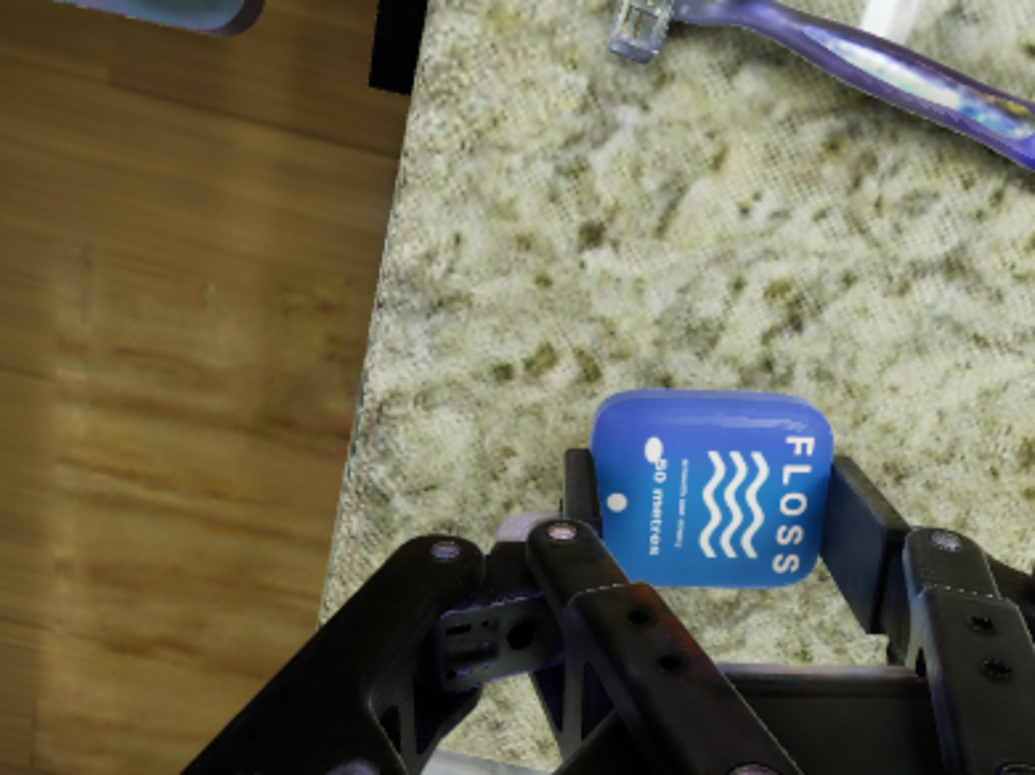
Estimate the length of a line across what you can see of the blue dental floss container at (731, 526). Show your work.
Real size ~ 4.4 cm
Edge pixels: (706, 589), (712, 390)
Size in pixels = sqrt((712 - 706)**2 + (589 - 390)**2) = 199 px
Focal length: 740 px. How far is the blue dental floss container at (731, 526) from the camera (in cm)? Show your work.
Depth = focal length * real size / size in pixels = 740 * 4.4 / 199 = 16.4 cm
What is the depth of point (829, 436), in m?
0.16
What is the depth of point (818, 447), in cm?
15.6
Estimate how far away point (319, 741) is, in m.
0.08
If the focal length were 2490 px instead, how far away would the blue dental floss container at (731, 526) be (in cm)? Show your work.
Depth = focal length * real size / size in pixels = 2490 * 4.4 / 199 = 55.1 cm
